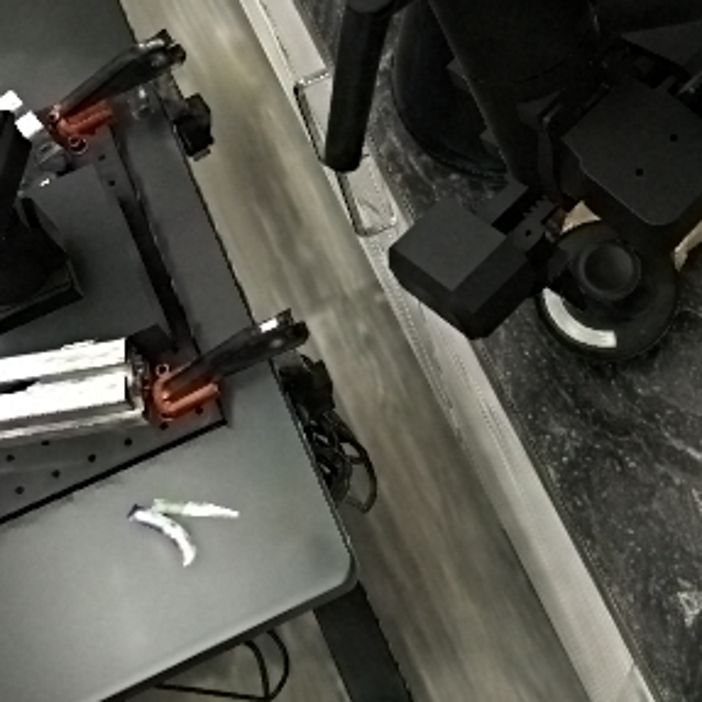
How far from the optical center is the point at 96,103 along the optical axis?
2.758 ft

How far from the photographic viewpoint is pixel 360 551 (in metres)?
1.435

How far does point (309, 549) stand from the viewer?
0.685 meters

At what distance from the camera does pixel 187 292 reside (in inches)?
30.93

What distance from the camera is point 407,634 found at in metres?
1.374

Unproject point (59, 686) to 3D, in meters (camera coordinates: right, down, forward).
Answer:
(-0.182, 0.214, 0.680)

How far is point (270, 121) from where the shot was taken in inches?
69.38

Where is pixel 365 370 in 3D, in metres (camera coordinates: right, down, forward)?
(0.025, 0.031, 1.546)

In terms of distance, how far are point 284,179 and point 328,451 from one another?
972mm

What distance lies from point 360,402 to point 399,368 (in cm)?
7.7

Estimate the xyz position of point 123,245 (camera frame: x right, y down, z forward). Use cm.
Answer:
(-15.1, -6.9, 74.8)

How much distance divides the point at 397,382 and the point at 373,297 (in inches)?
5.78

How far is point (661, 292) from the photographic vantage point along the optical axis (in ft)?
1.814

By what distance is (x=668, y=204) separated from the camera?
0.390 m

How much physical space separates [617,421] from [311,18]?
0.339 metres

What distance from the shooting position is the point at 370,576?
141.8 cm
